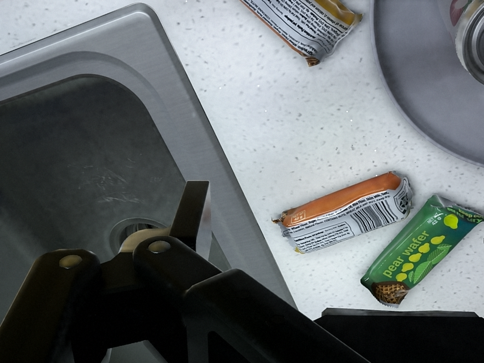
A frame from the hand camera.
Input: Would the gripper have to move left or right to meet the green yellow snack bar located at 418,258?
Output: right
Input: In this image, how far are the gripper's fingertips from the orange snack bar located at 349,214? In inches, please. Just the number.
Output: 10.4
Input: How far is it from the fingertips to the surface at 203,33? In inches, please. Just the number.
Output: 9.9
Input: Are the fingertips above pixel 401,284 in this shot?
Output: yes
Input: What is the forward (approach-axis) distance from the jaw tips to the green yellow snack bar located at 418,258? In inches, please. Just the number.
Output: 9.2
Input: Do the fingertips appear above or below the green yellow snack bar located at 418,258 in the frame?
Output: above
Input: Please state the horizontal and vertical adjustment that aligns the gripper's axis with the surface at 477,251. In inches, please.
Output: 6.8 right / 6.9 down
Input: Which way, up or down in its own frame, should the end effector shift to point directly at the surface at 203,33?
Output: up
